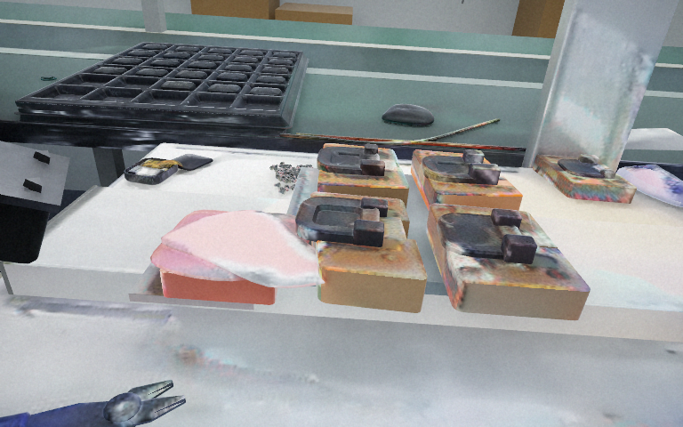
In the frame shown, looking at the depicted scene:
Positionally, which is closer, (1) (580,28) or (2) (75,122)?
(1) (580,28)

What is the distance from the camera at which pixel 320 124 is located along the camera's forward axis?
611 mm

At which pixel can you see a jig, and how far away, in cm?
[578,178], 46.5 cm

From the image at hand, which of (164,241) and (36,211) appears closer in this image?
(36,211)

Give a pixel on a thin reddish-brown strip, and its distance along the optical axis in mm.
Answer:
(333, 136), 562 mm

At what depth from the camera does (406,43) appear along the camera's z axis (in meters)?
1.243

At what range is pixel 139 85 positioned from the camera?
2.181 feet

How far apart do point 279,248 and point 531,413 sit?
153 mm

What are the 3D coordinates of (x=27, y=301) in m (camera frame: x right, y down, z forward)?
(-0.194, 0.054, 0.280)

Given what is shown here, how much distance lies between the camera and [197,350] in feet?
0.827

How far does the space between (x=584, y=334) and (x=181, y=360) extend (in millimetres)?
240

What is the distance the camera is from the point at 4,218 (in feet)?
0.325

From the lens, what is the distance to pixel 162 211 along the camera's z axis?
1.114ft

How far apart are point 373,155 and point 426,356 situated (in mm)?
164

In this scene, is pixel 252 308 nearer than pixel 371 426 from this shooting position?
No

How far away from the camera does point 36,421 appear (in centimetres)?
14.5

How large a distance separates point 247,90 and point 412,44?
728 millimetres

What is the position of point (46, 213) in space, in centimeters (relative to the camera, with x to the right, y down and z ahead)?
(-6.6, 0.0, 10.2)

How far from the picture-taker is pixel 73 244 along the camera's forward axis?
0.964ft
